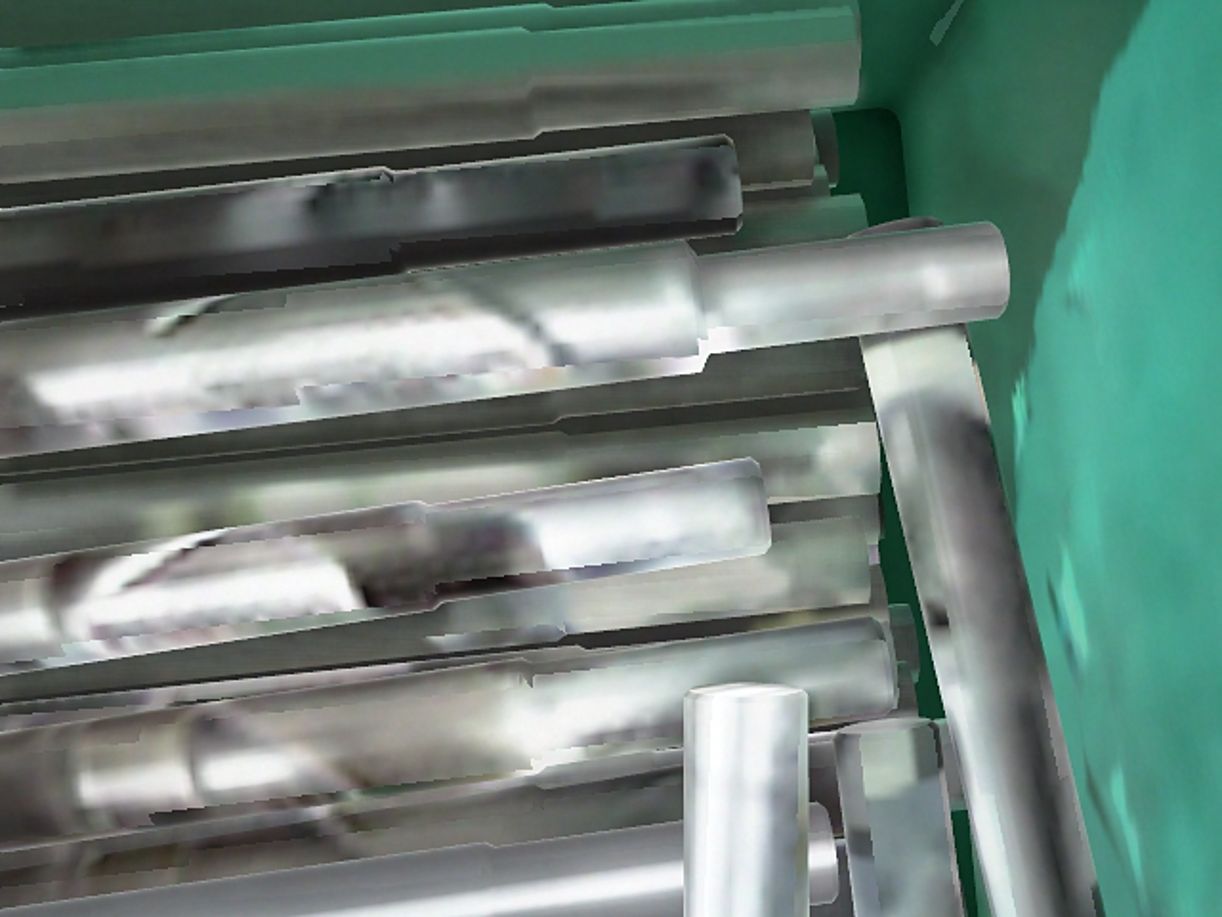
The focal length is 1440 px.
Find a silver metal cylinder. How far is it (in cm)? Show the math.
Pixel: (762, 874)
Edges: (684, 799), (807, 799)
Size in pixels = 807 - 684 = 123 px
Actual size ≈ 1.1 cm
Depth = focal length × actual size / size in pixels = 1440 × 1.1 / 123 = 12.9 cm
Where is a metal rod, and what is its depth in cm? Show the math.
Pixel: (961, 474)
Edges: (928, 638), (1034, 613)
Size in pixels = √((1034 - 928)² + (638 - 613)²) = 109 px
Actual size ≈ 1.1 cm
Depth = focal length × actual size / size in pixels = 1440 × 1.1 / 109 = 14.5 cm
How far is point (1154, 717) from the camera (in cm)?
13.5
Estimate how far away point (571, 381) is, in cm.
13.2
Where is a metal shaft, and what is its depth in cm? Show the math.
Pixel: (105, 587)
Edges: (371, 506), (388, 616)
Size in pixels = √((388 - 371)² + (616 - 506)²) = 111 px
Actual size ≈ 1.1 cm
Depth = focal length × actual size / size in pixels = 1440 × 1.1 / 111 = 14.3 cm
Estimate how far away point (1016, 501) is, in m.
0.174
